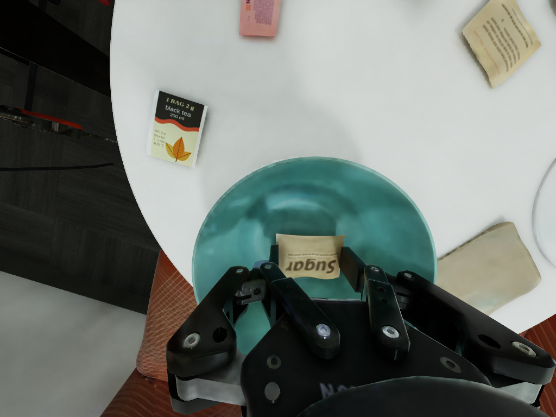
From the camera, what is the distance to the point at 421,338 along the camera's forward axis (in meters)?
0.07

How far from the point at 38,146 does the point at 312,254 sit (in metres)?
1.52

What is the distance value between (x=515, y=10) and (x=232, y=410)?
1.03m

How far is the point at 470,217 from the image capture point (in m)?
0.19

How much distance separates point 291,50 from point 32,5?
1.173ft

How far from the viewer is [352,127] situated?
0.17m

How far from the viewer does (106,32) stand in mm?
798

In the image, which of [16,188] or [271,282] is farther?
[16,188]

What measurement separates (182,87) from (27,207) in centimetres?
152.1

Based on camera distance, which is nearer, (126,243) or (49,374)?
(49,374)

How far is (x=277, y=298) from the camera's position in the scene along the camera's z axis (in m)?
0.09

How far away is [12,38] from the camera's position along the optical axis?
219mm

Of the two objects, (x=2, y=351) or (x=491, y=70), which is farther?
(x=2, y=351)

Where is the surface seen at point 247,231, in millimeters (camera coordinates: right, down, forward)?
(-31, 23, 177)

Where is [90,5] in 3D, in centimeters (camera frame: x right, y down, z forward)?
(-85.2, -92.3, 77.9)

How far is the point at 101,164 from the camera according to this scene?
84.0cm

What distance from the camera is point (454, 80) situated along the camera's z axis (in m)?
0.17
